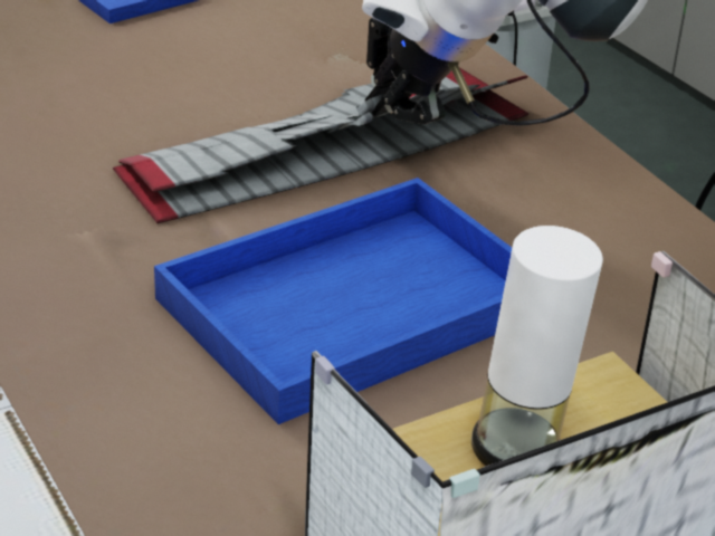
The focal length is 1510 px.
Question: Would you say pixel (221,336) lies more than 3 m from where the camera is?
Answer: no

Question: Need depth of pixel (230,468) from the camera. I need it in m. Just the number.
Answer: 1.28

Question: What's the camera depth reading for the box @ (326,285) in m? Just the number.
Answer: 1.50

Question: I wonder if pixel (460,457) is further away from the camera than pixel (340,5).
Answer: no

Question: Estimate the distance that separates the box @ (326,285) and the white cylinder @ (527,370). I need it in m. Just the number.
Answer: 0.50

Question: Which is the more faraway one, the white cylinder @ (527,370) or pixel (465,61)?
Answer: pixel (465,61)

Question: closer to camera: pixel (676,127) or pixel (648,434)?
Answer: pixel (648,434)

